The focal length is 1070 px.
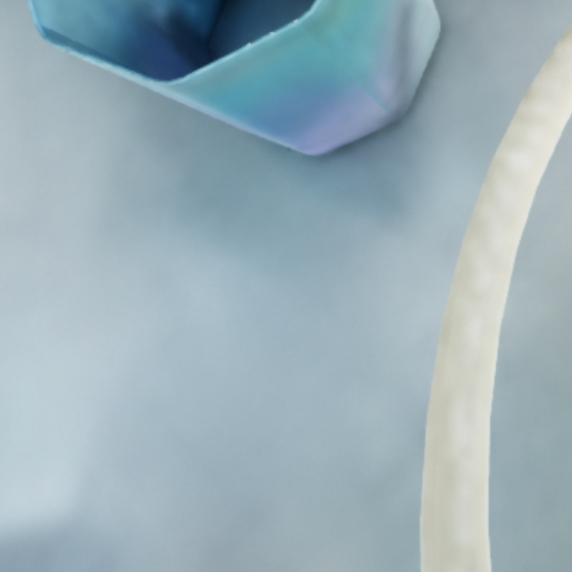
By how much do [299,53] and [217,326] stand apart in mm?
318

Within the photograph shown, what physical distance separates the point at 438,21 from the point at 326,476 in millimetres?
361

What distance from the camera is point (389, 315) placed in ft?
2.717

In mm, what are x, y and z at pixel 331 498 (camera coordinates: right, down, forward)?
(34, 162, 830)

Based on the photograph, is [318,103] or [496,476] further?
[496,476]

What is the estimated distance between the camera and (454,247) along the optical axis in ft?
2.680

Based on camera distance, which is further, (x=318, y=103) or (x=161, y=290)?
(x=161, y=290)

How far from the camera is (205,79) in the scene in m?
0.595

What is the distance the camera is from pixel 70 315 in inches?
36.12

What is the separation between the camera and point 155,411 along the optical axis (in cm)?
88.4

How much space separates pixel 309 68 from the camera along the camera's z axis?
0.641m

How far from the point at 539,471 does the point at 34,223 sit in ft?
1.549

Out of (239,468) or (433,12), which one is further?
(239,468)

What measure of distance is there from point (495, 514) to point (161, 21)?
0.446 metres

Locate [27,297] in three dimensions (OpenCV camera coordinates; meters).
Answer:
(-0.227, 0.010, 0.933)

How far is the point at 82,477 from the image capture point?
0.899m

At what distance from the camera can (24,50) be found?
3.145 ft
